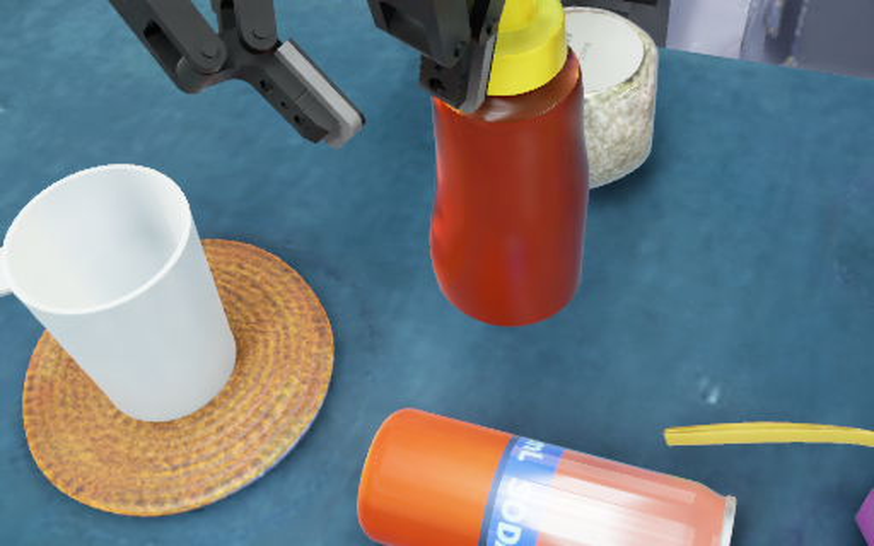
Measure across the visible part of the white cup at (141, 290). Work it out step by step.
Actual span ≈ 12.1 cm
Endpoints: (39, 193), (230, 375)
Span in the image = √((230 − 39)² + (375 − 193)²) = 264 px
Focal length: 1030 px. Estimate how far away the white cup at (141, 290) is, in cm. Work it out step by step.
Depth = focal length × actual span / span in the image = 1030 × 12.1 / 264 = 47.2 cm
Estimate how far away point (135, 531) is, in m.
0.46
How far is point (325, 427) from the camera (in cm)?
48.6
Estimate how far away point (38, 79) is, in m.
0.66
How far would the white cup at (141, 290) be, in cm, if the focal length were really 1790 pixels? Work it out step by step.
Depth = focal length × actual span / span in the image = 1790 × 12.1 / 264 = 82.0 cm
